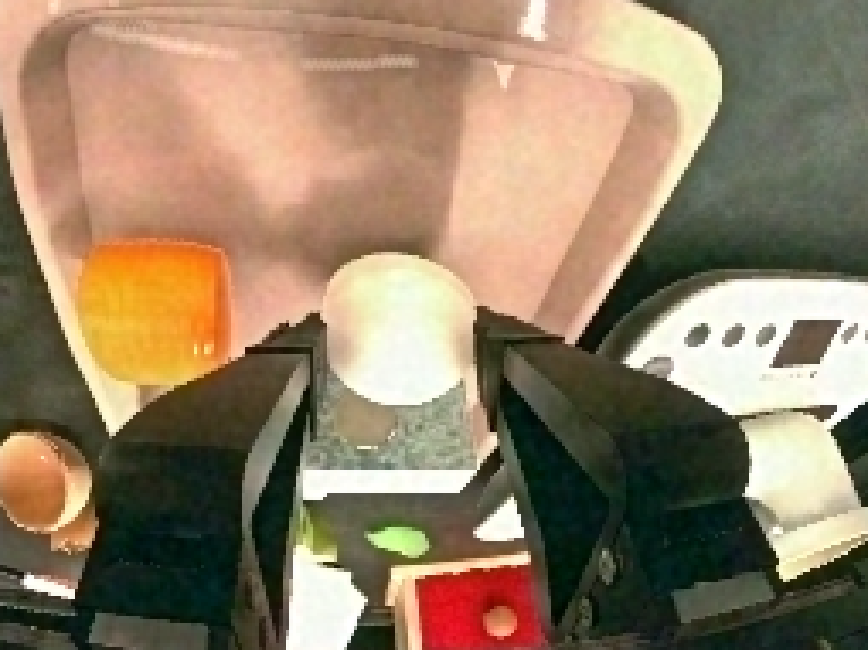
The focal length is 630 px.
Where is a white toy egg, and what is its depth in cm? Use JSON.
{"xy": [376, 307], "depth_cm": 13.0}
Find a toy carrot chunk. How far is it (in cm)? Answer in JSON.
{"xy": [168, 297], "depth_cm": 12.9}
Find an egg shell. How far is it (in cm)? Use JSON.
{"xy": [59, 478], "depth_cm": 24.6}
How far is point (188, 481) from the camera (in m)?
0.070
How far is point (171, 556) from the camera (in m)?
0.068
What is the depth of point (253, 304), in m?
0.171
